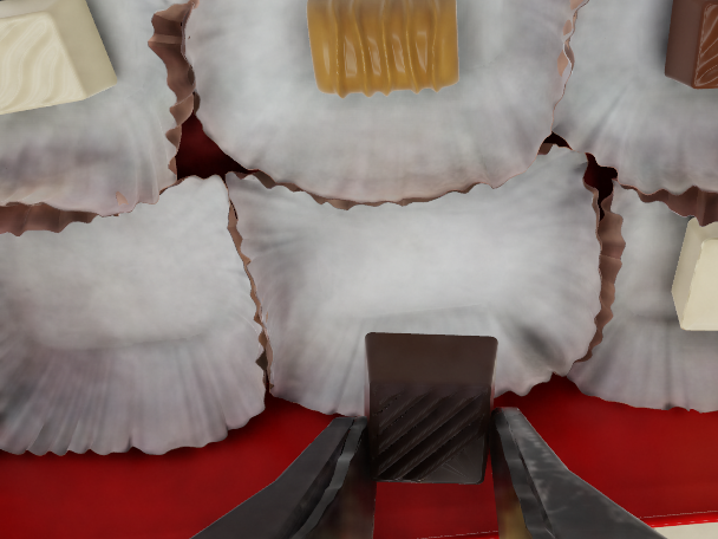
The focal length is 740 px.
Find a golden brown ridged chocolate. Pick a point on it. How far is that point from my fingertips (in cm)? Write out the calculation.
Where the fingertips would meet: pixel (424, 401), depth ~ 14.1 cm
Golden brown ridged chocolate: pixel (420, 56), depth ~ 15.0 cm
Forward = object depth - fingertip depth = 15.0 - 14.1 = 0.9 cm
Right of the fingertips ~ -0.1 cm
Down from the fingertips ~ -6.8 cm
Straight-line distance = sqrt(forward**2 + right**2 + down**2) = sqrt(0.9**2 + (-0.1)**2 + (-6.8)**2) = 6.9 cm
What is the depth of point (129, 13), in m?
0.16
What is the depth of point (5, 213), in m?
0.16
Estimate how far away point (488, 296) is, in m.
0.20
